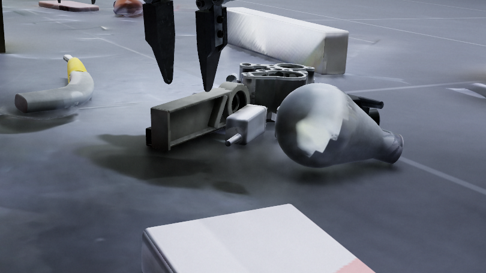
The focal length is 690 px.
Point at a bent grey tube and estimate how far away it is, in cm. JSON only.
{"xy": [76, 75], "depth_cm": 65.1}
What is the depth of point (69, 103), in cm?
59.8
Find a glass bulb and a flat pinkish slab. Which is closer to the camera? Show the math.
Glass bulb: at (330, 124), depth ≈ 44.0 cm
Flat pinkish slab: at (77, 6), depth ≈ 135.2 cm
Compare the depths: 44.0 < 135.2
Closer: glass bulb
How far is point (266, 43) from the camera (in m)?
0.913
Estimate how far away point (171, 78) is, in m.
0.518
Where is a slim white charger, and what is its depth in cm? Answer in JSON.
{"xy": [255, 115], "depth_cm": 52.3}
